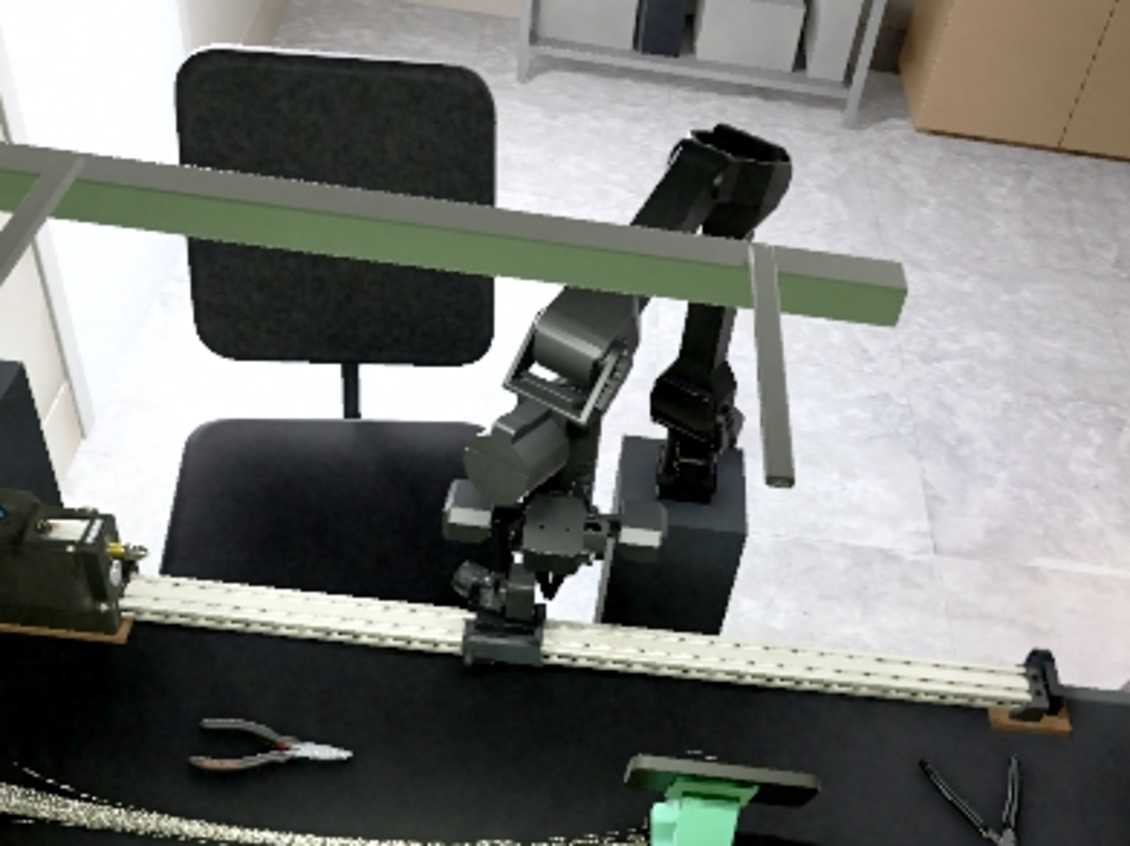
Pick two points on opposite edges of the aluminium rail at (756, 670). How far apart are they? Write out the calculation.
Actual span ~ 48.1 cm
Edges: (541, 649), (1048, 700)
Span in the image = sqrt((1048 - 541)**2 + (700 - 649)**2) = 510 px
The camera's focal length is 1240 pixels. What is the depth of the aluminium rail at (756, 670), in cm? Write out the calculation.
Distance from the camera = focal length * actual span / span in the image = 1240 * 48.1 / 510 = 116.9 cm
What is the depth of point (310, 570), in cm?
165.0
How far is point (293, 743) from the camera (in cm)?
104.9
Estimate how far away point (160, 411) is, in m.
2.499
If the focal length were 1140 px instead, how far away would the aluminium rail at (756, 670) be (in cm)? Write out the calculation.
Distance from the camera = focal length * actual span / span in the image = 1140 * 48.1 / 510 = 107.5 cm
